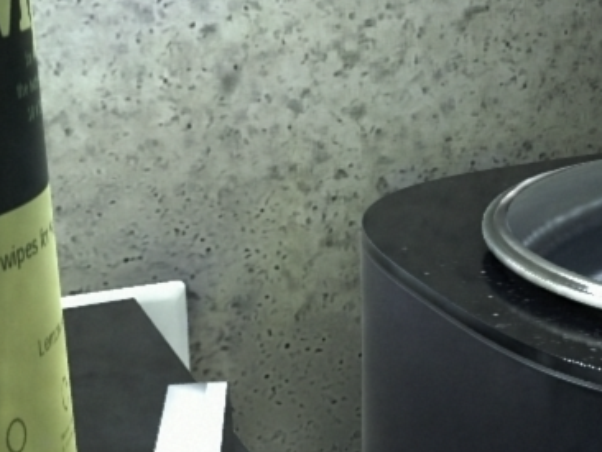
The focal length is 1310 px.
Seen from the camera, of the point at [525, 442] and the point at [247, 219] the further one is the point at [247, 219].
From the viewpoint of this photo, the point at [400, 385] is 0.501 meters away.
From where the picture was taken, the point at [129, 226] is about 0.589 meters away.
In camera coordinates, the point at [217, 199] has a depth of 0.601 meters.
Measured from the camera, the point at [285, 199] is 0.613 meters away.
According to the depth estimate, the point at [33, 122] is 0.240 meters from the camera.
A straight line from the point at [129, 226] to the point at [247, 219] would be 0.056 meters long.
